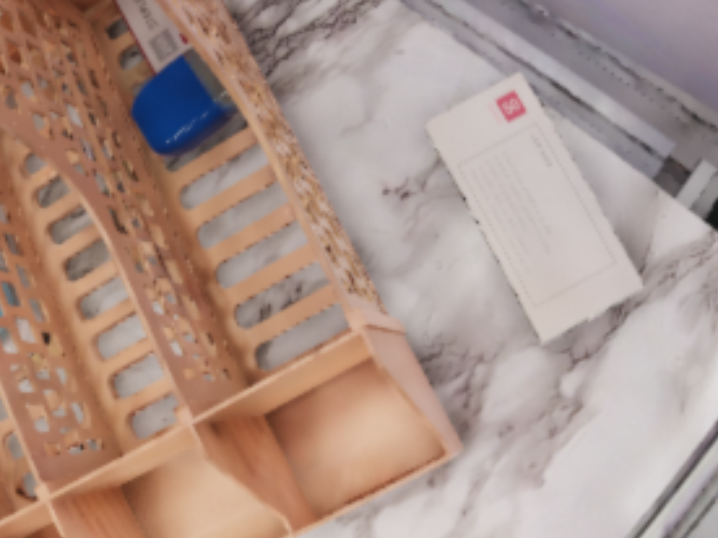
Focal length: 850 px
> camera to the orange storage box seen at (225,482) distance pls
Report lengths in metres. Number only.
0.400
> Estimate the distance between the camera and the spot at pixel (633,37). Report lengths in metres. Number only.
0.420
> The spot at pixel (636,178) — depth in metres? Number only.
0.398
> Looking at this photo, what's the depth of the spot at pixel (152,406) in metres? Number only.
0.437
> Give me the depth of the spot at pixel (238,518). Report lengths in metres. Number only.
0.396
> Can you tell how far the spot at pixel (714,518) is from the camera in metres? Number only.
0.372
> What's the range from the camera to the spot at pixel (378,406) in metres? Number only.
0.406
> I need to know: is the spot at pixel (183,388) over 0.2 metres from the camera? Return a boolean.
true
